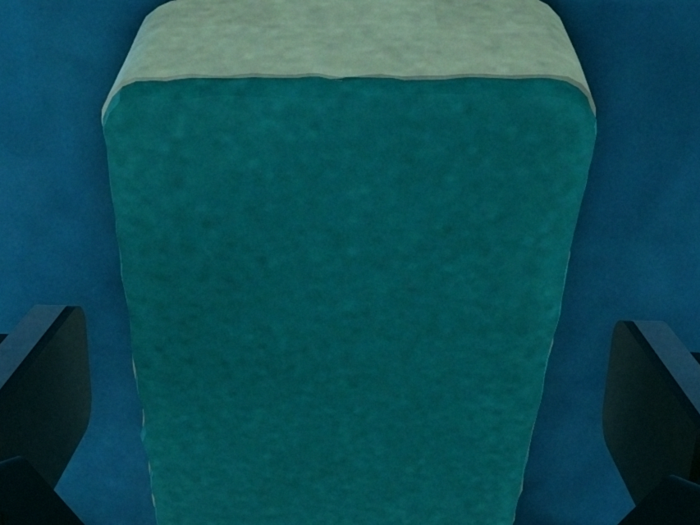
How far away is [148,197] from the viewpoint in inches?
4.96

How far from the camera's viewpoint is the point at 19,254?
0.174 m

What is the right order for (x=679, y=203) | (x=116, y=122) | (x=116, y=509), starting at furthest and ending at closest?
(x=116, y=509), (x=679, y=203), (x=116, y=122)

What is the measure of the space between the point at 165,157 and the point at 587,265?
8.7cm

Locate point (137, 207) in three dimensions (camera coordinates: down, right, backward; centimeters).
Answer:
(-0.8, -3.0, -12.7)

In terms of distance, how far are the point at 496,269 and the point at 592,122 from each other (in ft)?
0.085

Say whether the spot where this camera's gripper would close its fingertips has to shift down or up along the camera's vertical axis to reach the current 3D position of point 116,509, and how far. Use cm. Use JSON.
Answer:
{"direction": "down", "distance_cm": 4.5}

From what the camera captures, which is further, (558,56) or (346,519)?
(346,519)

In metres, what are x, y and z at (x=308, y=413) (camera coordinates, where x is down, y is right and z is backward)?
(0.025, -0.007, -0.152)

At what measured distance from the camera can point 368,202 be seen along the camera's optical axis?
0.415 feet

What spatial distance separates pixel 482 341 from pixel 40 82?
8.4 cm

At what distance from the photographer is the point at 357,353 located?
144 mm

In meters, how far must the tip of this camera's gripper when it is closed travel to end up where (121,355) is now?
0.058

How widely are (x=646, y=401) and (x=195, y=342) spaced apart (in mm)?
68

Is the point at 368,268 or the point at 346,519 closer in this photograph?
the point at 368,268

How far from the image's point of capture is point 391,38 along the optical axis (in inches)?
5.05

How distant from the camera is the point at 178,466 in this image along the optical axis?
0.161 metres

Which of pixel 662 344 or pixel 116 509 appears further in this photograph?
pixel 116 509

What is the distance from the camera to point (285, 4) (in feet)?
0.454

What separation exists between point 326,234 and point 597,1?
0.056 meters

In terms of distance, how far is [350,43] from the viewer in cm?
12.8

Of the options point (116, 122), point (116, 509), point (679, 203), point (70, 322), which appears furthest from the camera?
point (116, 509)

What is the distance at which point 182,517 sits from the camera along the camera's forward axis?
17.0 centimetres

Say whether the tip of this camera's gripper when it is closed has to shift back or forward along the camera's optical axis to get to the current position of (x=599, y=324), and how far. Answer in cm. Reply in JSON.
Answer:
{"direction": "forward", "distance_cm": 2.7}

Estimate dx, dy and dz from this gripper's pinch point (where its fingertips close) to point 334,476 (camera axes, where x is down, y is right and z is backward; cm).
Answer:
(2.3, -0.2, -0.7)

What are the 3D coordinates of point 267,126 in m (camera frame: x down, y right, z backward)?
(-0.018, -0.011, -0.119)
